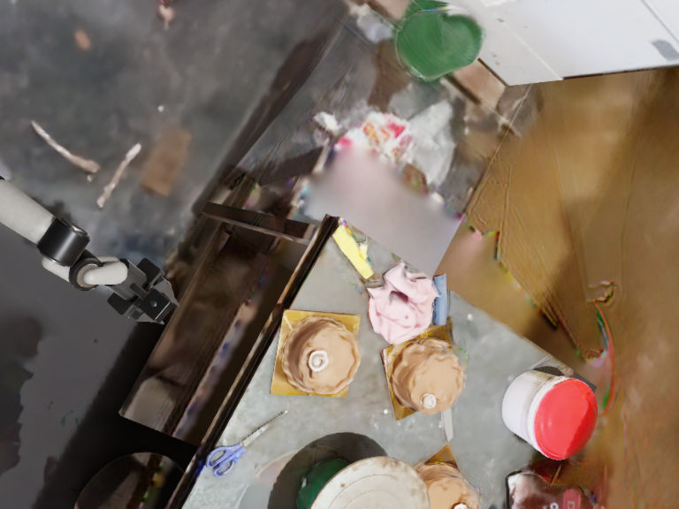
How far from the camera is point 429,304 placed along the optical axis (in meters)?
1.50

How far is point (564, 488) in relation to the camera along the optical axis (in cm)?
163.3

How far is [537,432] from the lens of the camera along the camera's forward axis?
1.58 metres

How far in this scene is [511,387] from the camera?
1.67 meters

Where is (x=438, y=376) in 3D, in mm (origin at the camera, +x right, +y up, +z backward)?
(200, -248, -1490)

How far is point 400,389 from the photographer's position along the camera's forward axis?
1.50 meters

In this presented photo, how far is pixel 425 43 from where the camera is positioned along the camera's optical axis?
7.558 feet

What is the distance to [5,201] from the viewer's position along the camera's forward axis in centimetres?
116.0

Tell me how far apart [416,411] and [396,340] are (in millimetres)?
176

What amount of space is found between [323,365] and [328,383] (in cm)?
5.6

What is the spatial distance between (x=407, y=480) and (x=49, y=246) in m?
0.75

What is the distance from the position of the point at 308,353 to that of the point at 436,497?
459 millimetres

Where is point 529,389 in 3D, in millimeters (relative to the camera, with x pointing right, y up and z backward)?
(420, -298, -1627)

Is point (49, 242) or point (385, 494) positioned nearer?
point (49, 242)

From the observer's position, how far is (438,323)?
154.0 centimetres

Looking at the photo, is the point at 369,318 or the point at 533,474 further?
the point at 533,474

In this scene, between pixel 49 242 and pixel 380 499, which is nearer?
pixel 49 242

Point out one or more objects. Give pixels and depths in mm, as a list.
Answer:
- green container [437,43]: 2263 mm
- white bucket [525,398]: 1617 mm
- pink cloth [409,303]: 1487 mm
- chocolate cake [334,360]: 1378 mm
- scissors [255,435]: 1391 mm
- yellow cloth [356,253]: 1427 mm
